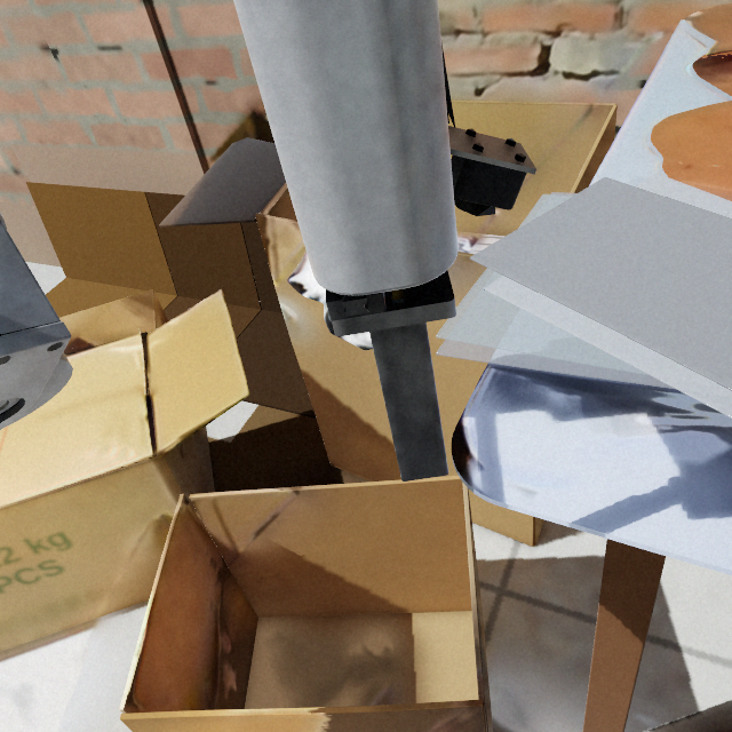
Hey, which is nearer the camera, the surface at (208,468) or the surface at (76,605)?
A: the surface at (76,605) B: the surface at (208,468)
A: the surface at (76,605)
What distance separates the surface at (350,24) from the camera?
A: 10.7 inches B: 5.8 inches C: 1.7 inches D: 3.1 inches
B: 5.8 inches
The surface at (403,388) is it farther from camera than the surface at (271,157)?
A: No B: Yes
A: No
